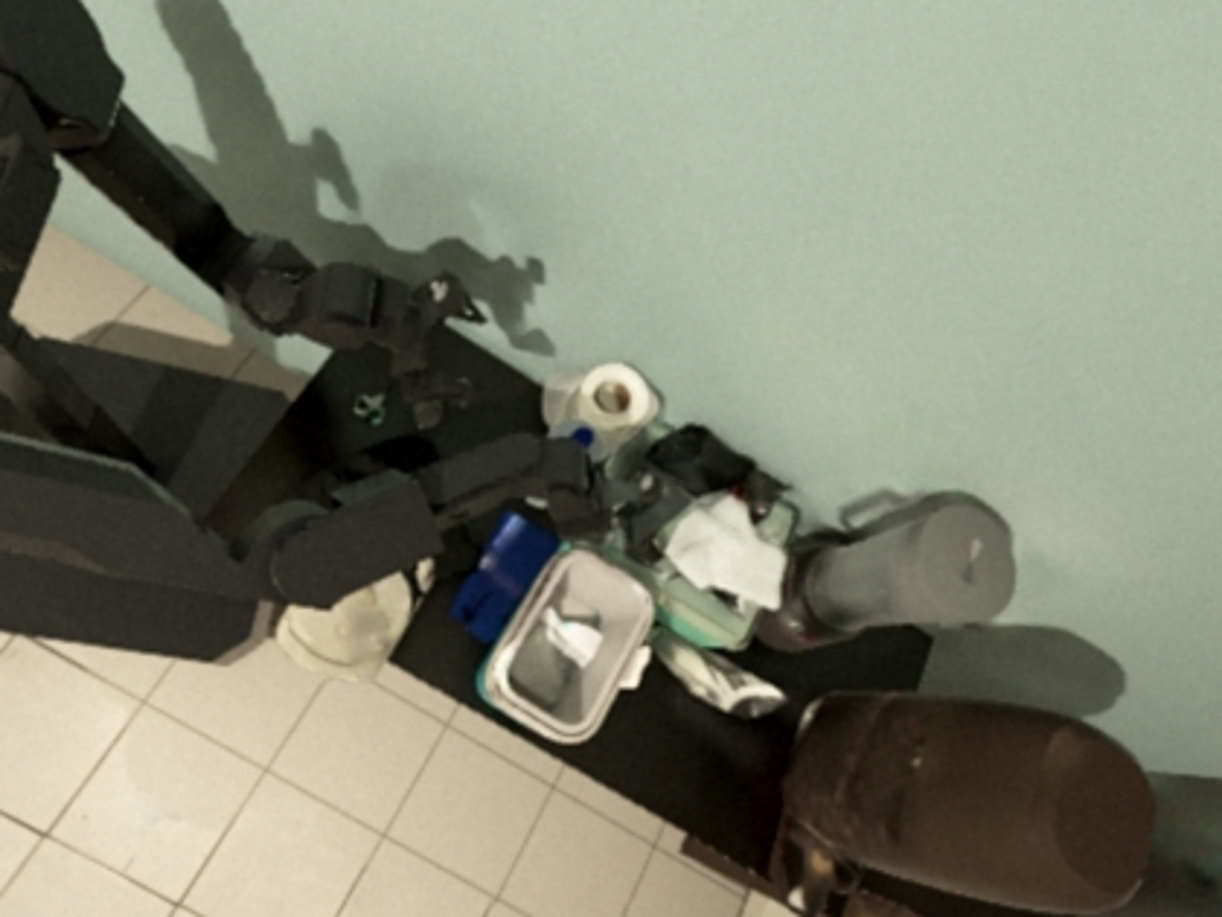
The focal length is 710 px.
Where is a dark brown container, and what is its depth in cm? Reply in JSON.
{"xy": [1069, 799], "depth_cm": 80.3}
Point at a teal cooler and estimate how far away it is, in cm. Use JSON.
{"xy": [594, 586], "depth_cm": 108.7}
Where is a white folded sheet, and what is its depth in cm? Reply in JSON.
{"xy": [723, 537], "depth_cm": 111.0}
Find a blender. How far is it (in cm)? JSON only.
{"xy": [970, 554], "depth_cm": 89.1}
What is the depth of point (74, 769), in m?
1.53
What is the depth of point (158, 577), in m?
0.63
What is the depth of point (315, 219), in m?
1.17
